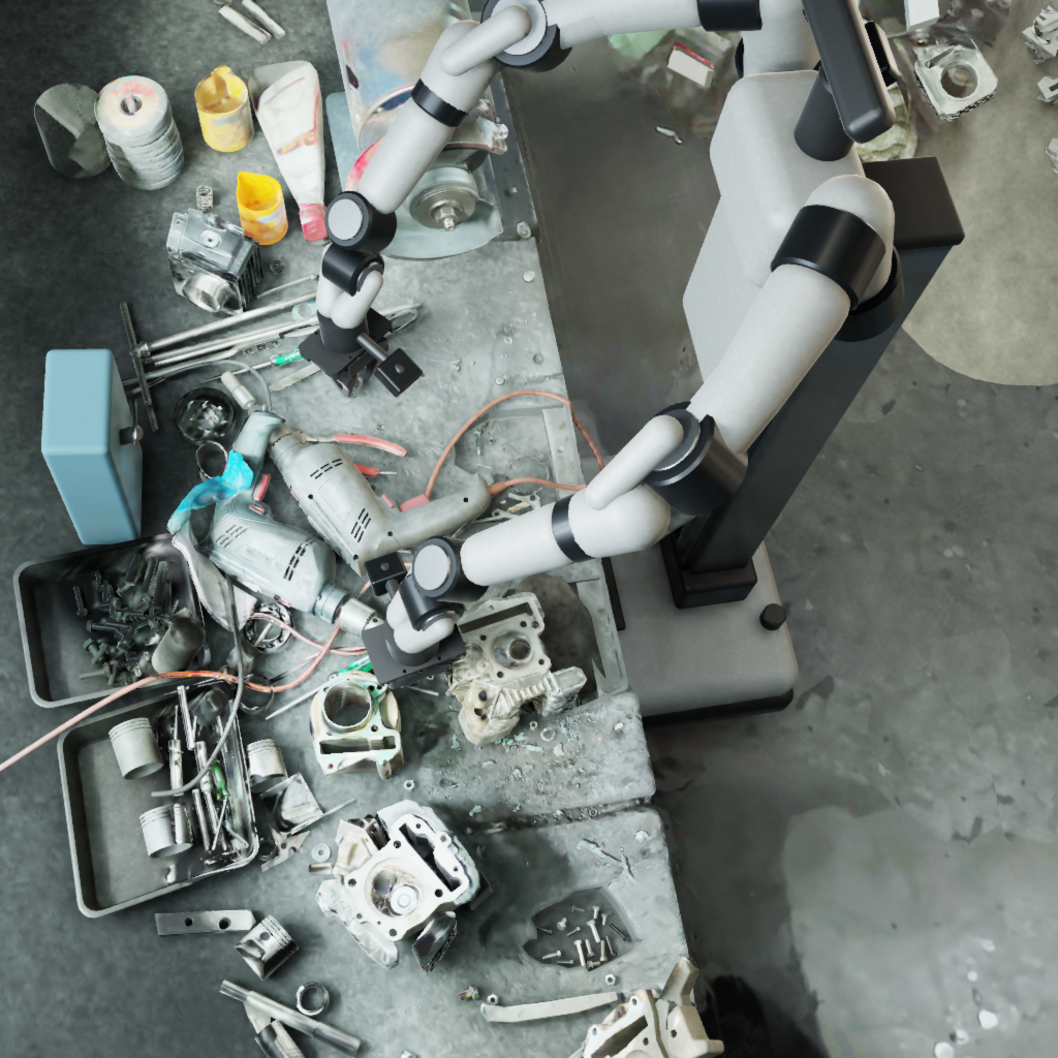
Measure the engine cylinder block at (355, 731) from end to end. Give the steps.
Actual size ≈ 11.5 cm
Edge pixels: (351, 671), (358, 772)
Size in the image = √((358 - 351)² + (772 - 671)²) = 101 px
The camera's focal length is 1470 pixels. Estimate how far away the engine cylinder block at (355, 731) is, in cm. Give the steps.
Depth = focal length × actual size / size in the image = 1470 × 11.5 / 101 = 167.4 cm
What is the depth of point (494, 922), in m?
1.627
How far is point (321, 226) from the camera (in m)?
1.918
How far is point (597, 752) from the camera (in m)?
1.710
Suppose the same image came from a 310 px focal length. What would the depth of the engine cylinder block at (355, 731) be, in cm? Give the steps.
Depth = focal length × actual size / size in the image = 310 × 11.5 / 101 = 35.3 cm
